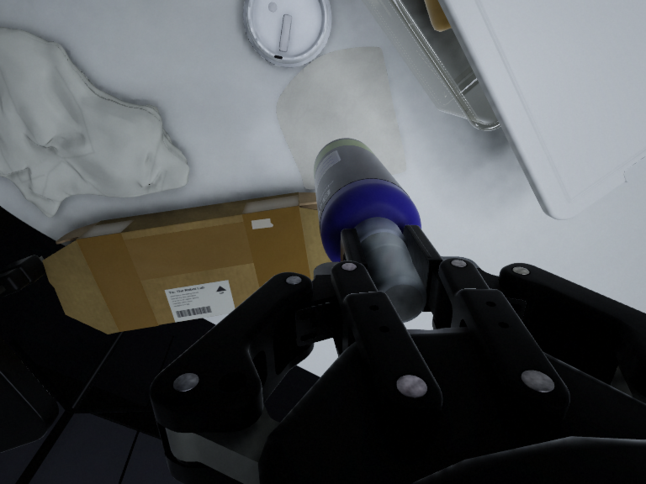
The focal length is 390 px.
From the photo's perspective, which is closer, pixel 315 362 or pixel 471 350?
pixel 471 350

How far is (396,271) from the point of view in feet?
0.440

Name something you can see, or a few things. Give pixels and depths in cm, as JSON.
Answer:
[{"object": "spray bottle", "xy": [353, 182], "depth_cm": 18.7}, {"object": "crumpled white cloth", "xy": [113, 135], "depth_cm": 39.9}]

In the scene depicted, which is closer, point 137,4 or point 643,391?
point 643,391

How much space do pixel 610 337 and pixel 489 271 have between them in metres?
0.464

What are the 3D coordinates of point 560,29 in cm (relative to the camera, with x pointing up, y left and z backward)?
(16.7, -18.7, -30.6)

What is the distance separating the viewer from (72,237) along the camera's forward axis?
0.428m

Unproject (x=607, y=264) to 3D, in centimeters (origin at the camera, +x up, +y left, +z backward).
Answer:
(-3.1, -40.1, -54.9)

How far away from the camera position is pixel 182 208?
473 millimetres

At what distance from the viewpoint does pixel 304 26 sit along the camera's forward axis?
1.292ft

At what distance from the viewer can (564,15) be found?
0.303 metres

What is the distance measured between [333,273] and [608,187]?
0.367 meters

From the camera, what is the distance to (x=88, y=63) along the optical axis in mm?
405

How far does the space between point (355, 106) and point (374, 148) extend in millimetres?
53

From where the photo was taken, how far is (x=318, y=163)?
0.274 metres

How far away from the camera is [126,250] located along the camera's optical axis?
42.4 centimetres

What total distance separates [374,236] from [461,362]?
0.076 metres

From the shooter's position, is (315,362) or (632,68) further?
(315,362)
